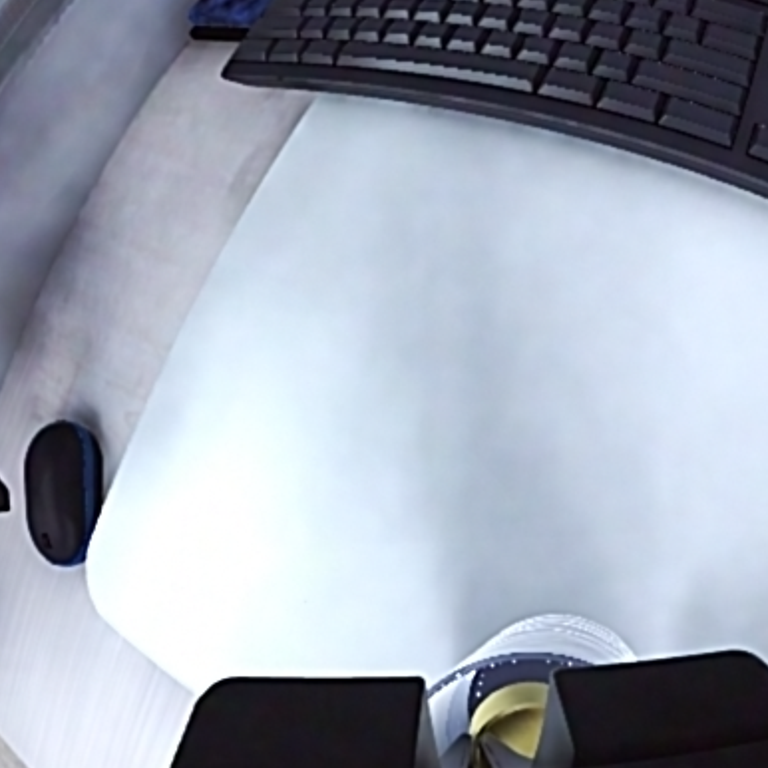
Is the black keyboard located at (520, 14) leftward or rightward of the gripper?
Right.
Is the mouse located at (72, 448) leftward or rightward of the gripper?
Left.
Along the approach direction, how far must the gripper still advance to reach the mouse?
Roughly 20.3cm.
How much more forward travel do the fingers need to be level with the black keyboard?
Roughly 21.1cm.
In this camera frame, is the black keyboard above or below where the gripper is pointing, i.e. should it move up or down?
Up.
